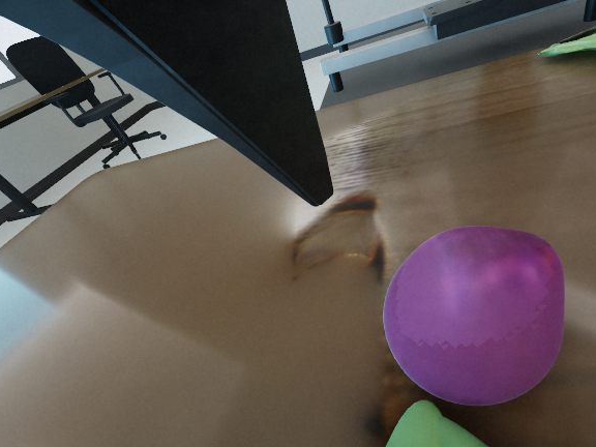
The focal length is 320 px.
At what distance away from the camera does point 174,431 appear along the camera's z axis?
0.13 m

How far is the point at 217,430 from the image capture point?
12.2 cm

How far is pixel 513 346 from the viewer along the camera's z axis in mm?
71

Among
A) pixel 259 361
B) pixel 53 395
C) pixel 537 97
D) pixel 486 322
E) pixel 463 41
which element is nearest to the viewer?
pixel 486 322

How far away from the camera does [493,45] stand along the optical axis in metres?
0.43

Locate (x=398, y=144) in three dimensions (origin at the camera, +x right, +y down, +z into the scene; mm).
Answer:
(75, -58, 229)

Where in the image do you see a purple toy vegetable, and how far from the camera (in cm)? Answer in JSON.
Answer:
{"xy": [501, 333], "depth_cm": 7.2}

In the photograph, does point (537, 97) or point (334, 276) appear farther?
point (537, 97)

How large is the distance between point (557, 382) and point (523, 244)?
1.95 inches

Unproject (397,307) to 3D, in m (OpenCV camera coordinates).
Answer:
(0.029, 0.024, 0.089)

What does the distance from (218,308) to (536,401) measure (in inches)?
5.47

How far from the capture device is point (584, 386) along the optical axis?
0.286ft

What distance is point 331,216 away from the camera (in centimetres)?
19.4

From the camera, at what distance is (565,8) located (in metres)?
0.43

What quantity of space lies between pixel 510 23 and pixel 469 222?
507 millimetres

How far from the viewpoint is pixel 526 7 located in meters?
0.36

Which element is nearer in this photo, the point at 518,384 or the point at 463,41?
the point at 518,384

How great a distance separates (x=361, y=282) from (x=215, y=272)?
9.2 cm
